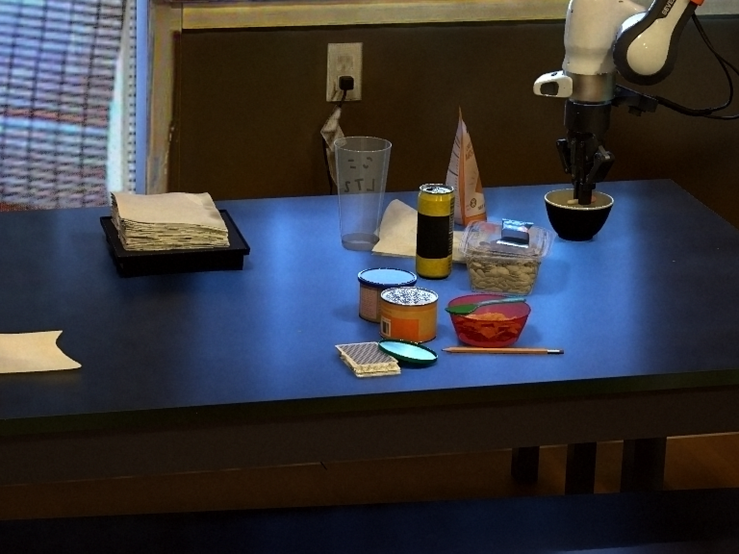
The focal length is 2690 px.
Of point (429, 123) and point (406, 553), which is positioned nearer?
point (406, 553)

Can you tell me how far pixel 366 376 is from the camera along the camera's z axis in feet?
12.41

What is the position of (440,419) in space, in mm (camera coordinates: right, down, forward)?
(100, 202, 3797)

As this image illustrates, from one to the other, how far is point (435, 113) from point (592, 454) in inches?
29.78

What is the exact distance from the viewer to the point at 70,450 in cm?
366.4

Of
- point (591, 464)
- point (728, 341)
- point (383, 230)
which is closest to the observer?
point (728, 341)

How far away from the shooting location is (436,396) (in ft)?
12.31

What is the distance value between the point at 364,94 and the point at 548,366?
1506 mm

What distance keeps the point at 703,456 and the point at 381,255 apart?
56.95 inches

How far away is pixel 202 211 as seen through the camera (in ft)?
14.07

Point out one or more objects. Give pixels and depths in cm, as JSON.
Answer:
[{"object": "black napkin holder", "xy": [180, 260], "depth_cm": 419.8}, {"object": "cards", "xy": [368, 349], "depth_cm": 385.3}, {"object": "tin can", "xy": [399, 320], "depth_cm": 391.4}]

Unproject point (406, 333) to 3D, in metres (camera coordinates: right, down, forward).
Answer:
(0.054, 0.082, 3.918)

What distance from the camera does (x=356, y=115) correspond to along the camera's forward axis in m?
5.26

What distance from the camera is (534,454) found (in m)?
5.37

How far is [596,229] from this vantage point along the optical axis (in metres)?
4.42

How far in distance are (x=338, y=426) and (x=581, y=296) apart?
1.891 feet

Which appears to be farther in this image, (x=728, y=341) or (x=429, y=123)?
(x=429, y=123)

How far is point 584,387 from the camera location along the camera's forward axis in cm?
381.2
